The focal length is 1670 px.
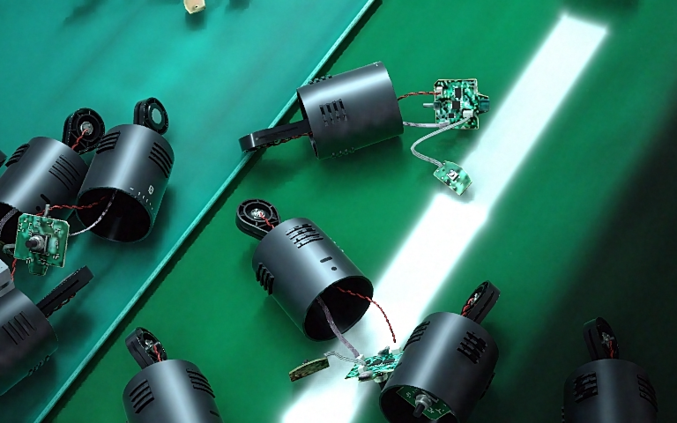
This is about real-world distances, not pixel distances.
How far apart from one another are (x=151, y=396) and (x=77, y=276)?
4.68 inches

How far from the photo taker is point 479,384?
3.402 ft

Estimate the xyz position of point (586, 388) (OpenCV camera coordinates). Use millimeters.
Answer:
(150, 107, 1008)

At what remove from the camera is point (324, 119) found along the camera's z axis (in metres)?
1.181

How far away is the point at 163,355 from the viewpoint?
109.9cm

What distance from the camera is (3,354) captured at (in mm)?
1063

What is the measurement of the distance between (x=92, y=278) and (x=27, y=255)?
0.050m

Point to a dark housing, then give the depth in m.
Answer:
(444,366), 1.024 m

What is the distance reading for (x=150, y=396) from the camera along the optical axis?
102.9 centimetres

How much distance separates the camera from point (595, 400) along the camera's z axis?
1002mm

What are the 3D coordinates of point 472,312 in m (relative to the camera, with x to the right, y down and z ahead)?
(0.087, 0.065, 1.077)

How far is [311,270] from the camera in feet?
3.555

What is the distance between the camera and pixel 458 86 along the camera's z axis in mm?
1207

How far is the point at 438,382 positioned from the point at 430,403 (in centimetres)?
2.6

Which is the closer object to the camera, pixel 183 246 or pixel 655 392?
pixel 655 392

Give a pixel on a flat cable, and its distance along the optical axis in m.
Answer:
(340, 337), 1.095 m

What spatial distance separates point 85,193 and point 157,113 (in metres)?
0.091

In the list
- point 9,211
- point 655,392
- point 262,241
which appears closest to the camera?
point 655,392

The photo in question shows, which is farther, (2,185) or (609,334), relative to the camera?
(2,185)
